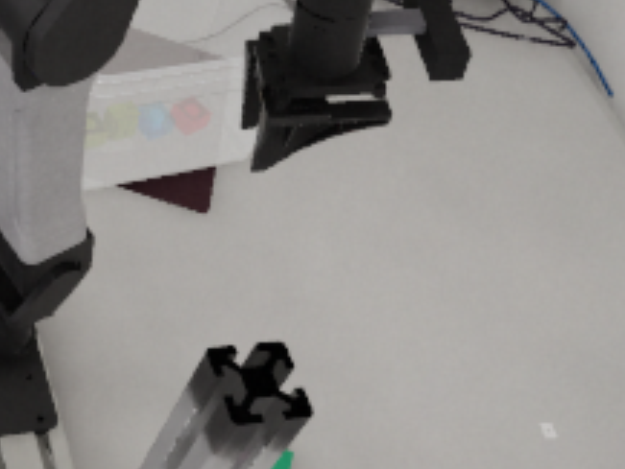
1. distance from camera to the point at <364, 401>? Answer in cm. Just the number.
105.2
2. What's the distance to the point at <519, 421> from the camera position? Answer in cm. Just the number.
111.3
3. the camera and the point at <50, 125> more than 98 centimeters apart? (Y/N)
N
4. Report the depth value at the point at <597, 53>. Answer in cm. Just the number.
159.0
5. Could you estimate how far the point at <283, 179> is from the camera? Answer in cm. Just the number.
121.2
6. I'd like to know which is nearer the camera: the point at <275, 410> or the point at <283, 297>.
point at <275, 410>
7. From the point at <283, 297>, how far is the point at <275, 410>? Answer in cm. Just the number.
62.2
